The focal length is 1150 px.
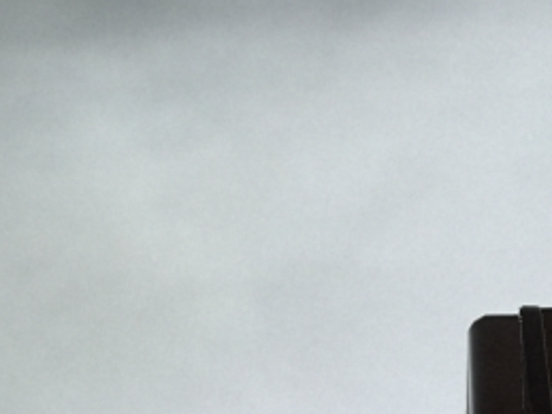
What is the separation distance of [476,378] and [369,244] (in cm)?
20.8

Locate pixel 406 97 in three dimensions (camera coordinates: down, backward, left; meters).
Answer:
(-0.027, -0.278, -0.031)

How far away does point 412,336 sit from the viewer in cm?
31.9

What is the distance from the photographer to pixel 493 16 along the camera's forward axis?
26.7 cm

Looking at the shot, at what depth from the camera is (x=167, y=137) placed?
0.281 m

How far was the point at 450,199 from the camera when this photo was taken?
0.295 m

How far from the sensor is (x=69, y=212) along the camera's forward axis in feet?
0.956

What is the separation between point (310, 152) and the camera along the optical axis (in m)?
0.285

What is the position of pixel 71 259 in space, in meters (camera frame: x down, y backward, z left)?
(0.013, -0.299, 0.051)

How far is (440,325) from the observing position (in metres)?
0.318

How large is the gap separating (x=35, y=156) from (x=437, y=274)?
10.7 centimetres

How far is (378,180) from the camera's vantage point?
0.953ft

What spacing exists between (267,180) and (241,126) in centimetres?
1.6

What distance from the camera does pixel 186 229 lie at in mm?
296

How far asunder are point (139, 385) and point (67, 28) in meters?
0.106

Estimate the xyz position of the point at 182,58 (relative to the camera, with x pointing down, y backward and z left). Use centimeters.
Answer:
(-3.4, -27.0, 2.1)
